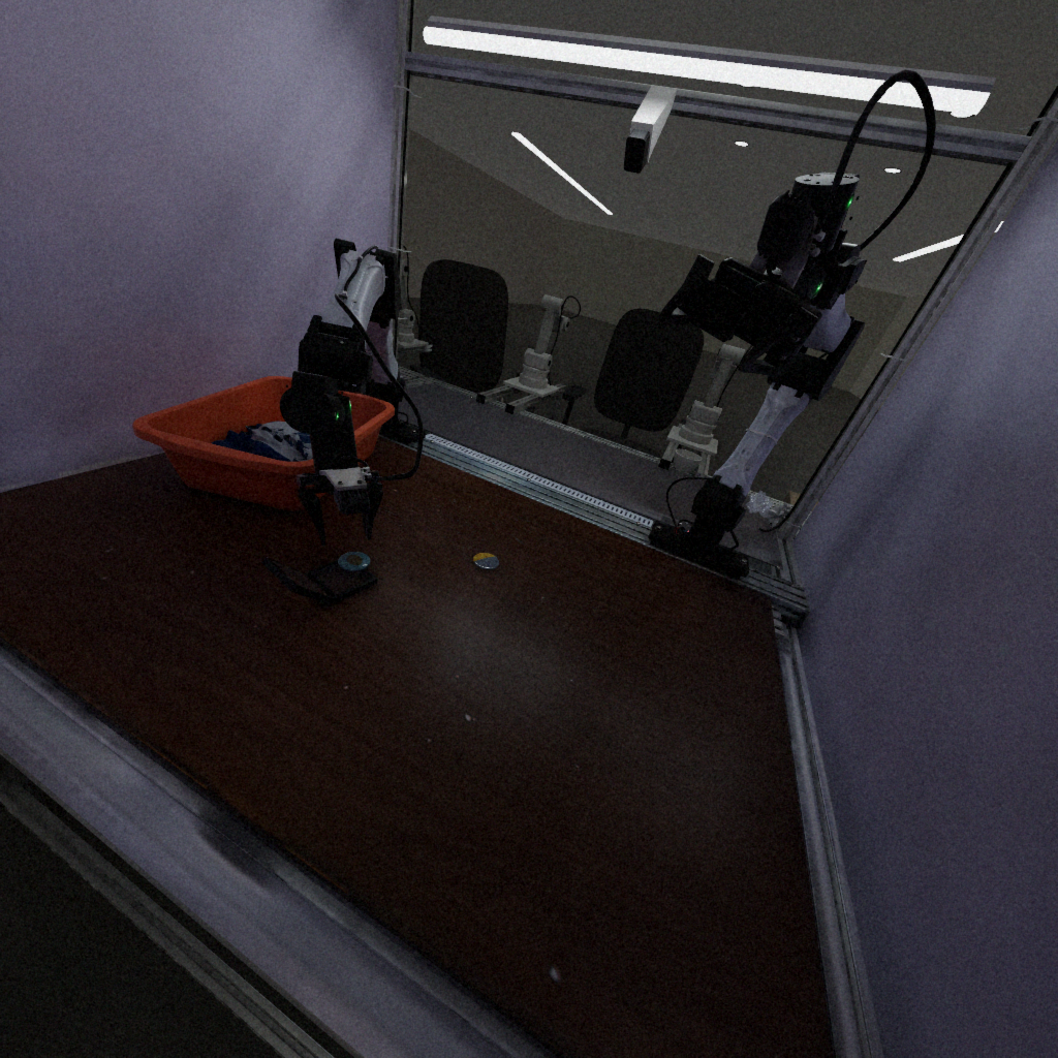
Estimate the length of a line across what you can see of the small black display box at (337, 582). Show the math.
True size ≈ 12.8 cm
Endpoints: (278, 579), (374, 584)
Size in the image = √((374 − 278)² + (584 − 579)²) = 96 px
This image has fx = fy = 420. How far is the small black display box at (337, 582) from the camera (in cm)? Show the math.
Depth = focal length × true size ÷ size in the image = 420 × 12.8 ÷ 96 = 56.0 cm
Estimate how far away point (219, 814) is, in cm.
35.7
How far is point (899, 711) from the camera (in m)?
0.487
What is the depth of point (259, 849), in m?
0.343
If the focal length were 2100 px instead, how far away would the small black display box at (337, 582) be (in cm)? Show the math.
Depth = focal length × true size ÷ size in the image = 2100 × 12.8 ÷ 96 = 280.0 cm
